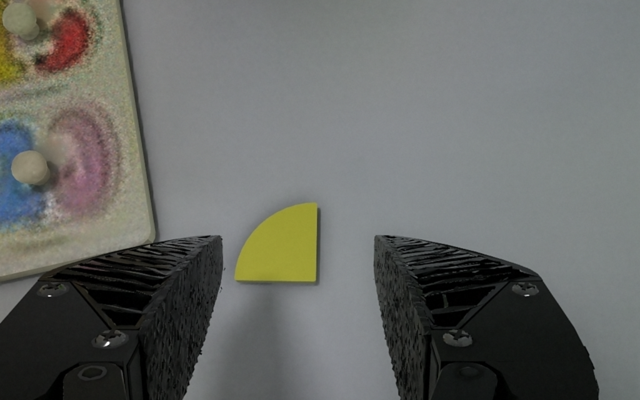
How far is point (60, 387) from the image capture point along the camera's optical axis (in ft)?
0.332

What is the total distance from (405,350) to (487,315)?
0.072 ft

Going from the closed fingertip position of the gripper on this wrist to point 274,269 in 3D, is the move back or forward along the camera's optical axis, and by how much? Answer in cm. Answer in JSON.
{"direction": "forward", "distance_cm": 4.2}

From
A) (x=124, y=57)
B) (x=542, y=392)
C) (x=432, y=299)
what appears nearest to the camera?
(x=542, y=392)

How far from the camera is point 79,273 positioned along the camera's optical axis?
5.36 inches

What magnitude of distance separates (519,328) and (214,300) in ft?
0.270

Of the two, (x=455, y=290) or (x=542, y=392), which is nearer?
(x=542, y=392)

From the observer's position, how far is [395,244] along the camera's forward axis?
6.40 inches

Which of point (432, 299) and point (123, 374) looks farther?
point (432, 299)

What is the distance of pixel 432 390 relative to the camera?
112mm

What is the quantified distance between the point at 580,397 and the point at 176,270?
0.255 ft

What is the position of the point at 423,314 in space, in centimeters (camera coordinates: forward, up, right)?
(11.8, -2.0, 1.8)

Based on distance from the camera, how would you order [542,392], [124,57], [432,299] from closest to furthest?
[542,392] → [432,299] → [124,57]

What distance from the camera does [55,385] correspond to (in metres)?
0.099

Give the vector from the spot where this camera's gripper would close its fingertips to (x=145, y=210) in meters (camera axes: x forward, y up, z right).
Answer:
(0.044, 0.010, -0.052)

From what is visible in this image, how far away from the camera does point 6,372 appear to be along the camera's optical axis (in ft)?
0.332

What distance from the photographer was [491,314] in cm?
11.9

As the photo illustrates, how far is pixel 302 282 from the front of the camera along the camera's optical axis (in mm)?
227

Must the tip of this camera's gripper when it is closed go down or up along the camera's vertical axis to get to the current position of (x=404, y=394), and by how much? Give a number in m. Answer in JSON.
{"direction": "down", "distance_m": 0.024}

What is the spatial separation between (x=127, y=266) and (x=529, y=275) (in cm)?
8.0

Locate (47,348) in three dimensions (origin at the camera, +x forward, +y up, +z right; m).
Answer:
(0.108, -0.023, -0.042)

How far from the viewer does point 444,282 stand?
0.132 meters

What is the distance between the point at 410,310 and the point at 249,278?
0.104 m

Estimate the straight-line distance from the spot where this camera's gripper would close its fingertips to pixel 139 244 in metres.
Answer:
0.067

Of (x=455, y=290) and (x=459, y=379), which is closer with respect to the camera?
(x=459, y=379)

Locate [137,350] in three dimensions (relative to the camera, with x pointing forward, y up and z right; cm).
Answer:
(11.2, -2.4, -2.9)

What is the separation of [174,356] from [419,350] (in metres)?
0.047
